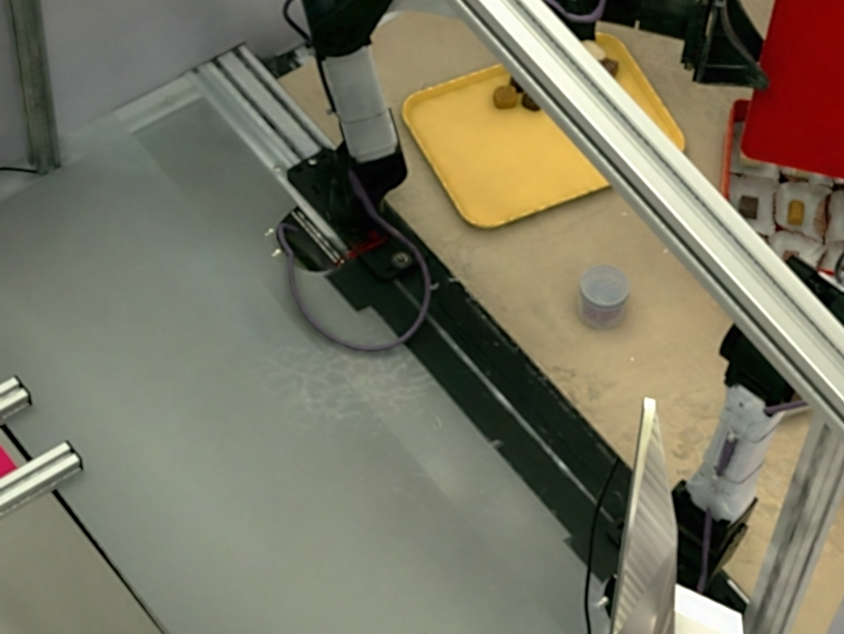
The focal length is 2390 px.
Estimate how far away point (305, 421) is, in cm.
270.9
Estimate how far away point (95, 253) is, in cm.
279.4
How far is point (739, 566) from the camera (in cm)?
268.3
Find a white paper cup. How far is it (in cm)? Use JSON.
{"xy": [816, 202], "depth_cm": 294.6}
